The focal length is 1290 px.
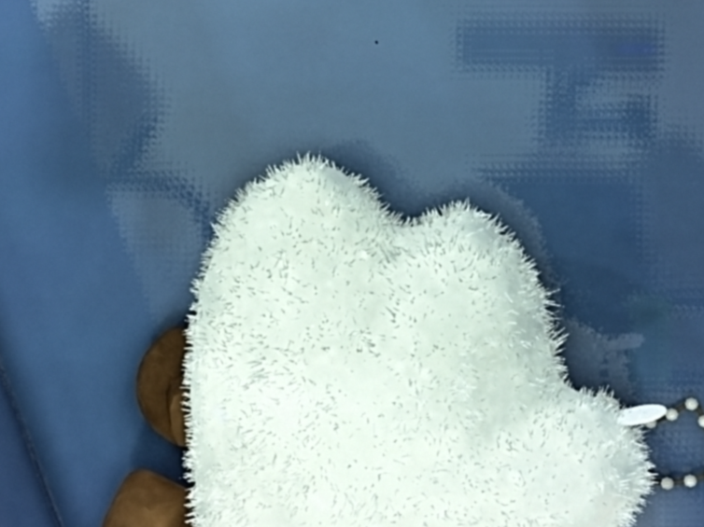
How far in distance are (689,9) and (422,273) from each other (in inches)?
2.63

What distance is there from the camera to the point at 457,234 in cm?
19.7

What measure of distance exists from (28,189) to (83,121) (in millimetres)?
17

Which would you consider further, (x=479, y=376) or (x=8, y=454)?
(x=8, y=454)

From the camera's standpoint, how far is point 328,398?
0.637ft

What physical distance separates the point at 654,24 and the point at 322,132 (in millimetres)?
60

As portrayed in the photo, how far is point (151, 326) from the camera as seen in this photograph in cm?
24.1

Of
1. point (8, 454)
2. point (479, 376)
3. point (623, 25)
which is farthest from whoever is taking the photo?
point (8, 454)

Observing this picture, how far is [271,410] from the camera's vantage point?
0.647ft

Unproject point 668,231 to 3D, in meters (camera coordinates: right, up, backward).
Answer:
(0.054, 0.005, -0.222)

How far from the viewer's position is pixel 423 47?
0.22 metres

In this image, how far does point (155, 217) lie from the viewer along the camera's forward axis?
237 millimetres

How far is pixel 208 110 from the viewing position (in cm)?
23.1

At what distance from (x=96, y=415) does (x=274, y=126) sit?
0.217 feet

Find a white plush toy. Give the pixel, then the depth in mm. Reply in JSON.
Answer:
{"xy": [422, 387], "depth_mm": 193}

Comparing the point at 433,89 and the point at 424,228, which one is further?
the point at 433,89

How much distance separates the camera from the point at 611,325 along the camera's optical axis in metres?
0.23

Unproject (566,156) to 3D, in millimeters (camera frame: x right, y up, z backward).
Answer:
(37, 18, -222)
